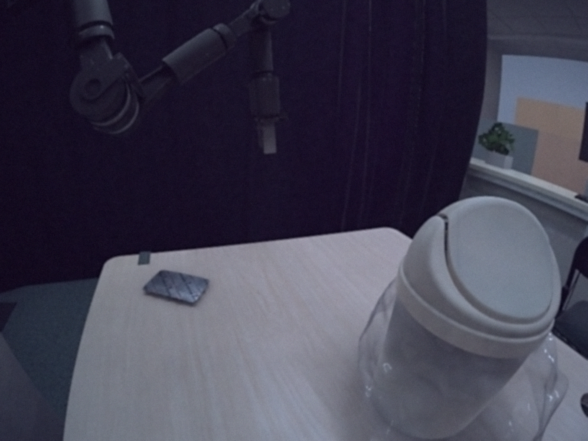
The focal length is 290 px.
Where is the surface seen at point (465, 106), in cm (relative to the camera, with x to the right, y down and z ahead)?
(86.4, -57.4, 118.5)

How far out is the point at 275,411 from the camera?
0.705ft

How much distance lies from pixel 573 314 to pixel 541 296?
3.183ft

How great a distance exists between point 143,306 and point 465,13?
5.740 feet

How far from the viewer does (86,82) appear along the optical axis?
26.9 centimetres

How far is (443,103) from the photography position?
131.9cm

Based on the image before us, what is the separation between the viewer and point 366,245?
0.55 meters

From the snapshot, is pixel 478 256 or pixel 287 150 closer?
pixel 478 256

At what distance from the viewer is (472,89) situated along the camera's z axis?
1.10m

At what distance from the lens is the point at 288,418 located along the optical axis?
209 mm

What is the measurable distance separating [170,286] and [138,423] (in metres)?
0.20

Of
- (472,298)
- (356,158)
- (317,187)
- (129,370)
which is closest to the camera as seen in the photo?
(472,298)

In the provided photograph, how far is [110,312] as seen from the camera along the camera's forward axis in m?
0.30

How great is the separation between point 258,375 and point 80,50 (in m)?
0.52

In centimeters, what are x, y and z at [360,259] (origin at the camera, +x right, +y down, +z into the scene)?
(11.7, 6.9, 49.4)

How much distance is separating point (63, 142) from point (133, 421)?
56.24 inches

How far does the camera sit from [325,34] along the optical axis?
4.233 feet

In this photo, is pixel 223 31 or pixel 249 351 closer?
pixel 249 351

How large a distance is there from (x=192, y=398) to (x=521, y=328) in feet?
0.87

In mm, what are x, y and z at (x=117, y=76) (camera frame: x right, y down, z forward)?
(-223, -183, 282)

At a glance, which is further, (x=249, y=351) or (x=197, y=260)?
(x=197, y=260)

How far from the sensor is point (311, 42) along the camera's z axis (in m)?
1.27

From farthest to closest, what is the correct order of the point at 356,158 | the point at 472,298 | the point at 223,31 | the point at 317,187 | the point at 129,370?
the point at 356,158
the point at 317,187
the point at 223,31
the point at 129,370
the point at 472,298
